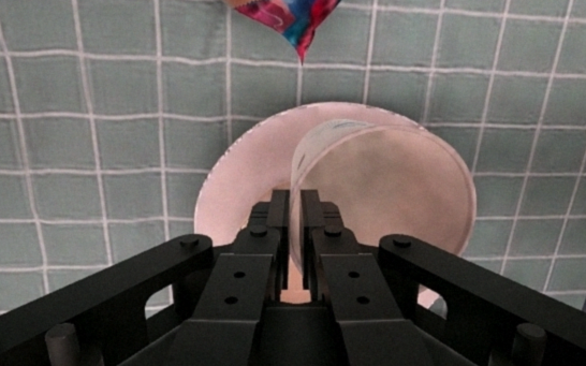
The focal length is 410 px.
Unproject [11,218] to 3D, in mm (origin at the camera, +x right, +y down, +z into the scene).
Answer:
(-201, 25, 291)

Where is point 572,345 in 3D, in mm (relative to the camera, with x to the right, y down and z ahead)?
(50, 29, 72)

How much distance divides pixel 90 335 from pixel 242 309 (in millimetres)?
35

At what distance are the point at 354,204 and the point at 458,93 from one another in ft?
0.467

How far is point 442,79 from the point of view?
293mm

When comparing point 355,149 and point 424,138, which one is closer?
point 424,138

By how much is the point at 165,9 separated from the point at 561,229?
14.20 inches

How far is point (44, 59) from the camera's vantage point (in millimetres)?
258

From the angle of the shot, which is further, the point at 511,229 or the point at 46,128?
the point at 511,229

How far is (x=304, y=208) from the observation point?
135mm

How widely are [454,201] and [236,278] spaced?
0.111 m

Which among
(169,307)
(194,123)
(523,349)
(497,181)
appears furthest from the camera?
(497,181)

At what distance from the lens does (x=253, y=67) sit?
0.275 m

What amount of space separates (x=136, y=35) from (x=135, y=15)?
12 millimetres

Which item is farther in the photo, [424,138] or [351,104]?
[351,104]

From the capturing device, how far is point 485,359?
0.286ft

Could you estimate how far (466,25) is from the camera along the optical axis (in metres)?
0.282

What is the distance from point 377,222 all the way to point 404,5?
158 mm

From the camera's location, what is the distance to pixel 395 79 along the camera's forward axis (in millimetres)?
289

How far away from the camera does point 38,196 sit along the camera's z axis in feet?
0.943

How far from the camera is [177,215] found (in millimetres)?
305

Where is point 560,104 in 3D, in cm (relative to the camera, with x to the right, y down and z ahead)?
(20.6, -6.0, 31.1)

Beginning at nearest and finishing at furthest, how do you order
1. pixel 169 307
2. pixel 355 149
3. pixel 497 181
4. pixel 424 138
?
pixel 169 307, pixel 424 138, pixel 355 149, pixel 497 181
